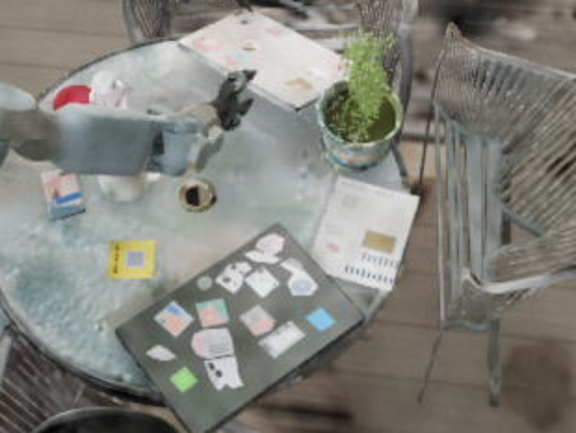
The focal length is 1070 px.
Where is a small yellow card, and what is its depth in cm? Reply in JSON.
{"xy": [129, 266], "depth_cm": 188.7}
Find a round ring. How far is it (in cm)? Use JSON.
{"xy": [212, 199], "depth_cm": 196.3}
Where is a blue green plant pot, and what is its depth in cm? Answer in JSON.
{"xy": [359, 121], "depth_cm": 194.2}
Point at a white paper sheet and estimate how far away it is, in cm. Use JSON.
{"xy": [344, 246], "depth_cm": 189.8}
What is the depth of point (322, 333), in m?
1.770
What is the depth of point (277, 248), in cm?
187.0
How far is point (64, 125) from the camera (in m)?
1.544
